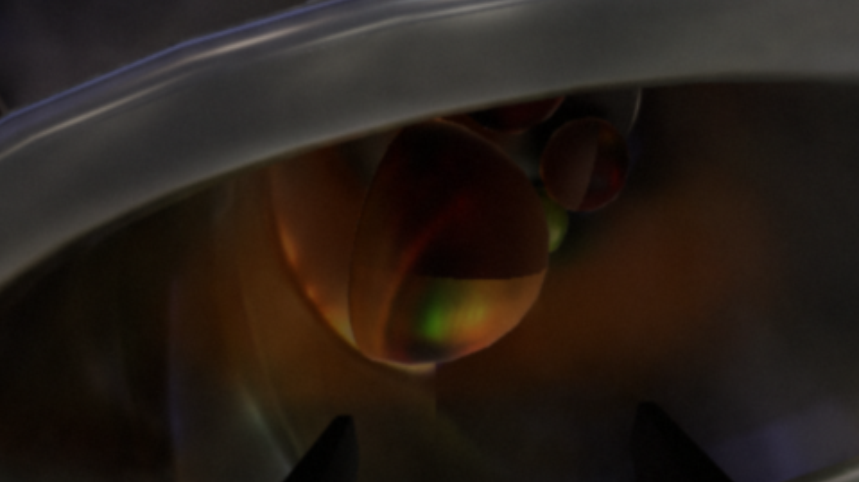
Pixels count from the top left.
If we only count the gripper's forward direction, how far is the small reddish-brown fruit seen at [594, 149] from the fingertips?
6.3 centimetres.

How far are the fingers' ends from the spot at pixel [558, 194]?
7.1 centimetres.

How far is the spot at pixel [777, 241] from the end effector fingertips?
8.6 centimetres.

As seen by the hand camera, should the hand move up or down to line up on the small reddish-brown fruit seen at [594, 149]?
Up.

